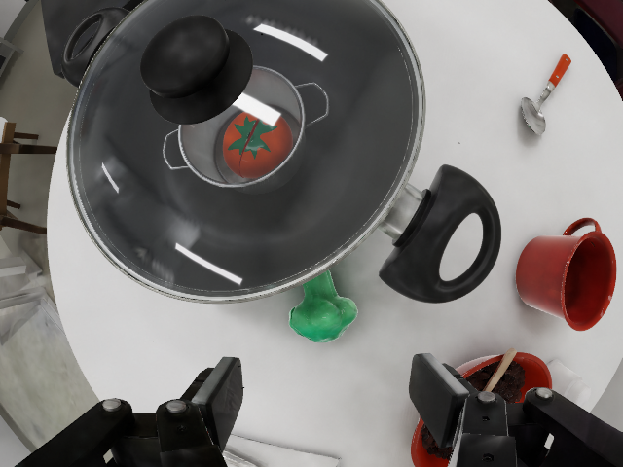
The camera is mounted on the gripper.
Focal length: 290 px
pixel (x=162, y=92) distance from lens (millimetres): 106
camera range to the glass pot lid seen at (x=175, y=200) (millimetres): 135
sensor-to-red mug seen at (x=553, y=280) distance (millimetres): 186
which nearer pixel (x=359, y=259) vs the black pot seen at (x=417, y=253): black pot seen at (x=417, y=253)
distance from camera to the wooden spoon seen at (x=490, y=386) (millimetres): 210
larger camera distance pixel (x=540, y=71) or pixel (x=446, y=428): pixel (x=540, y=71)
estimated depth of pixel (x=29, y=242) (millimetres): 1093
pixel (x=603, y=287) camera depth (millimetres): 178
